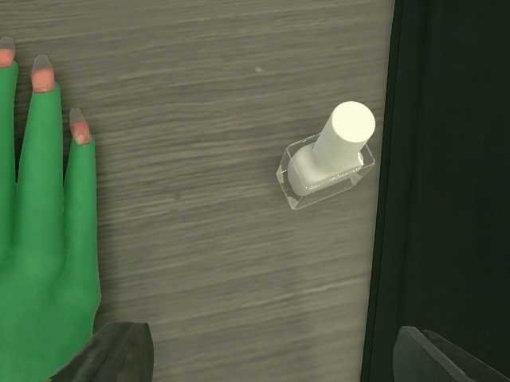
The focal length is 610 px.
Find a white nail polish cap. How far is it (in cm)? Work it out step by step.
Location: (358, 119)
Edge pixels: (325, 126), (362, 147)
Size in the image = sqrt((362 - 325)**2 + (147 - 126)**2) = 43 px
Real size ~ 1.5 cm
Distance = focal length * real size / size in the image = 610 * 1.5 / 43 = 21.3 cm
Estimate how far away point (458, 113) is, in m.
0.283
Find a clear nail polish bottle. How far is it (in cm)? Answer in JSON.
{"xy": [300, 166], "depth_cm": 23.9}
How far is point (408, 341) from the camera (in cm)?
11.3
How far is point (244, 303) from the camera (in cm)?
25.1
